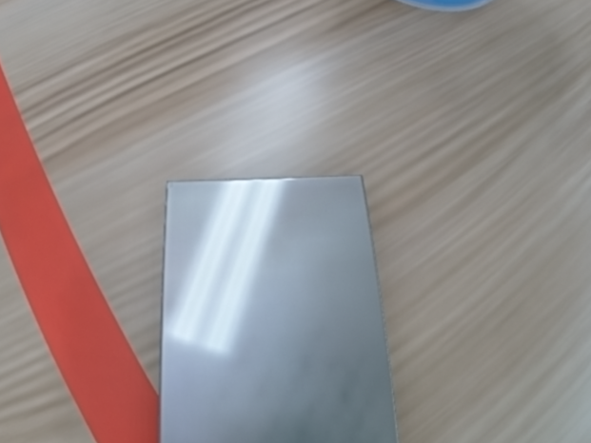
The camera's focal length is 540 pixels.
Estimate how far from the lens the spot at <457, 128> is.
(A) 0.02 meters (B) 0.05 meters (C) 0.09 meters (D) 0.17 meters
D
Is the spot at <104, 236> more remote from the camera than the spot at <296, 438>?
(A) No (B) Yes
B
The spot at <286, 71> is how far from the camera?
(A) 0.61 meters (B) 0.17 meters (C) 0.32 meters (D) 1.13 meters
B
